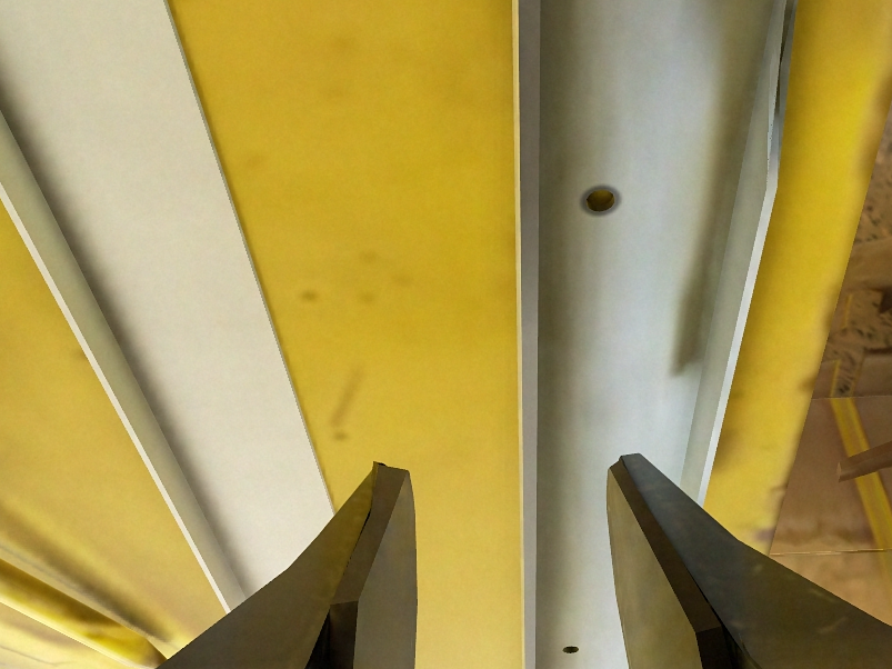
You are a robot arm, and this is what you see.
How far forward is the point at (308,523), measured from the fingertips along where the gripper points? (Unit: inches) Just the number.
1.5

Does aligning the hand with the point at (161,485) involve moving right? Return a boolean.
False

How much more forward travel do the fingers need to be level with the point at (201,440)? (Unit: inches) Just the number.
1.6

Is the gripper more to the left than the point at (201,440) is? Return a boolean.
False

From the wrist camera, does the point at (308,523) show up left or right of the gripper?
left

How far from the camera would you say the point at (161,485) is? (Unit: inches) Just the number.
7.9

